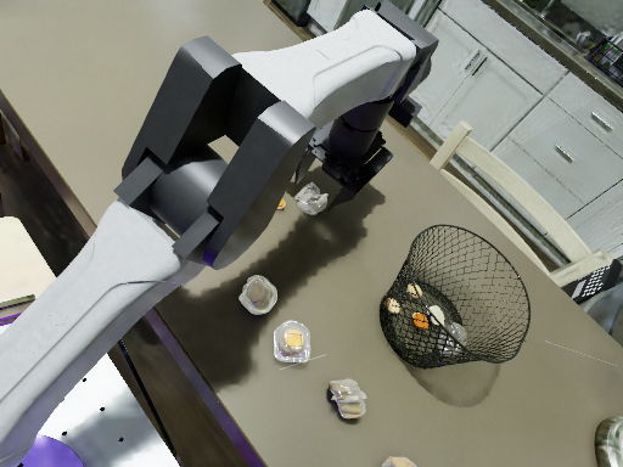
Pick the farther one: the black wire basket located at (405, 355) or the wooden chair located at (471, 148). The farther one is the wooden chair.
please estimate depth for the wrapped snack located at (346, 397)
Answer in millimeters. Maybe 409 mm.
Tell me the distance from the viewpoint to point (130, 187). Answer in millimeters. 254 mm from the camera.
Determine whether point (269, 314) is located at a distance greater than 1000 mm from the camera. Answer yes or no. no
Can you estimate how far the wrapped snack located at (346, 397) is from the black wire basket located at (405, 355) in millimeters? Best guess: 135 mm.
